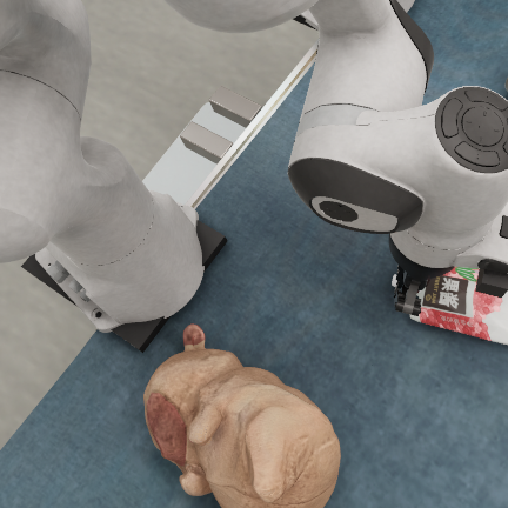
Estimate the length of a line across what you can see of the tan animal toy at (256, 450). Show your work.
True span ~ 21.7 cm
Endpoints: (149, 382), (329, 497)
Apparent span = sqrt((329 - 149)**2 + (497 - 382)**2) = 214 px
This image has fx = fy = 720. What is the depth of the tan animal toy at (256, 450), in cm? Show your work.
Distance = focal length * true span / apparent span = 720 * 21.7 / 214 = 73.0 cm
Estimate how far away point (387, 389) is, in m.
0.794
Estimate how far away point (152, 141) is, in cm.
189.3
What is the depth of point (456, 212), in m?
0.545
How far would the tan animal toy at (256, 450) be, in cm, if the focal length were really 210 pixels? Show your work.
Distance = focal length * true span / apparent span = 210 * 21.7 / 214 = 21.3 cm
